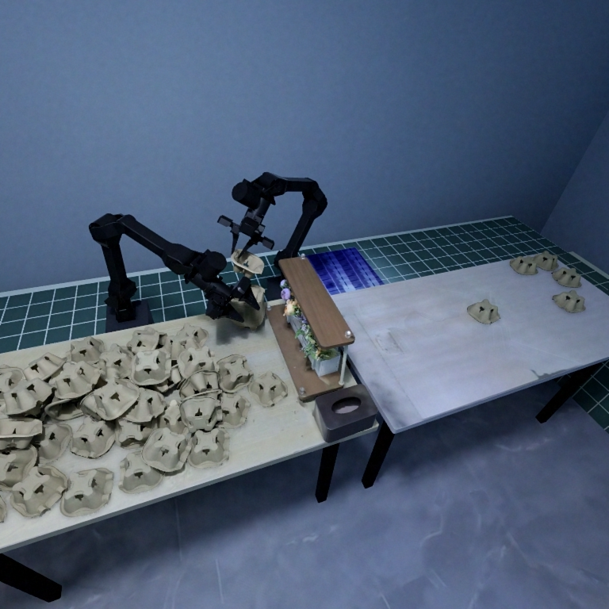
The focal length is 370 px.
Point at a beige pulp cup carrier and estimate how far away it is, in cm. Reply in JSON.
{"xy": [249, 271], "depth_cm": 116.4}
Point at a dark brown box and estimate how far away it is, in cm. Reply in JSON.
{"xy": [346, 405], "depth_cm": 110.5}
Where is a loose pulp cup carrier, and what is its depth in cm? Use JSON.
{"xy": [197, 460], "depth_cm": 94.3}
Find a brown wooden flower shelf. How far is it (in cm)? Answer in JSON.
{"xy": [327, 326], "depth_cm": 100.9}
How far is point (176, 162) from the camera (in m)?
1.71
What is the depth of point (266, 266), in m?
2.12
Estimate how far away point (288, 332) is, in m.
1.26
